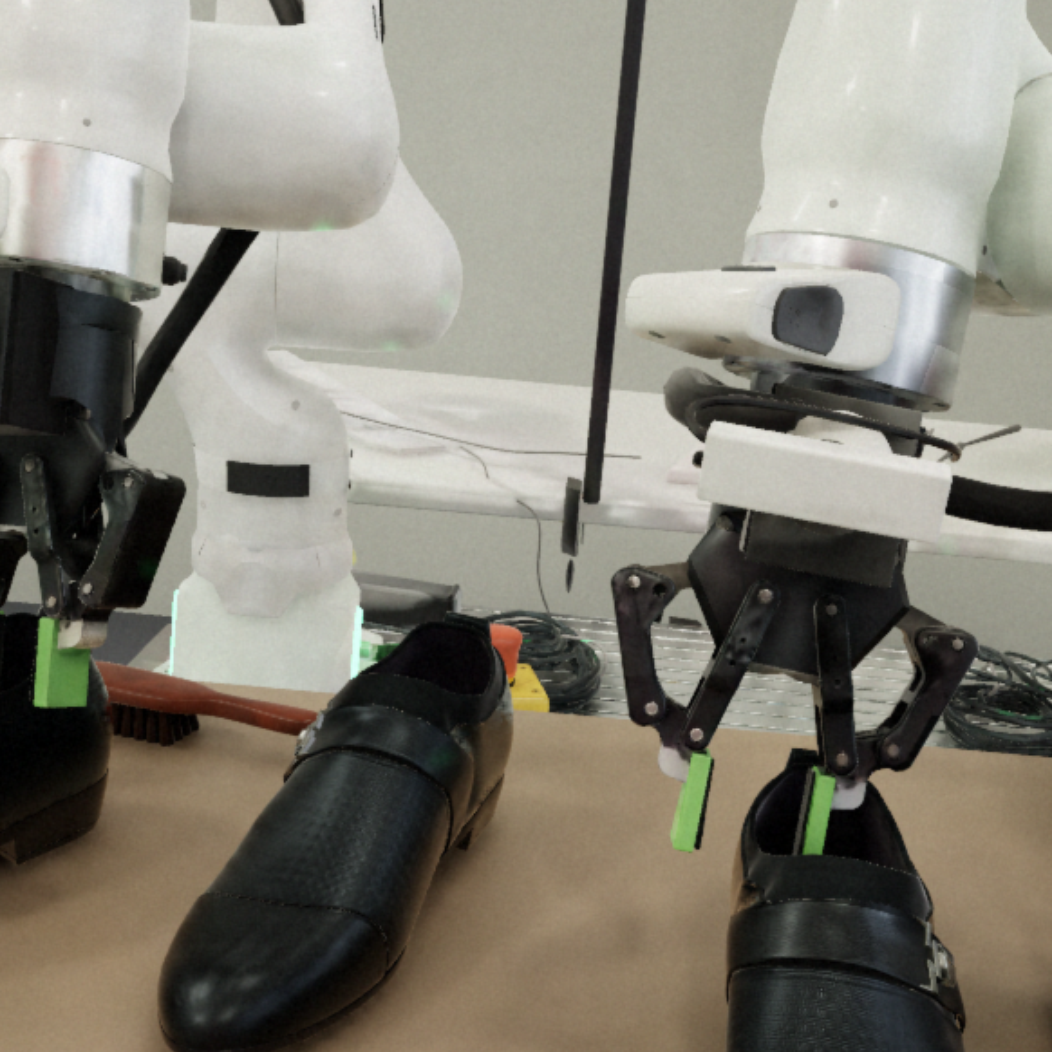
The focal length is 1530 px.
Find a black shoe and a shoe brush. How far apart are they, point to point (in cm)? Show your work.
Black shoe: at (351, 846), depth ≈ 60.9 cm
Shoe brush: at (152, 696), depth ≈ 81.4 cm
Difference across the image ≈ 15.0 cm
Depth difference = 81.4 − 60.9 = 20.5 cm
Straight-line distance = √(difference across the image² + depth difference²) = √(15.0² + 20.5²) = 25.4 cm
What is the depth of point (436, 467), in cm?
160.7
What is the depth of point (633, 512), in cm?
153.4
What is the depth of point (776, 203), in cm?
55.6
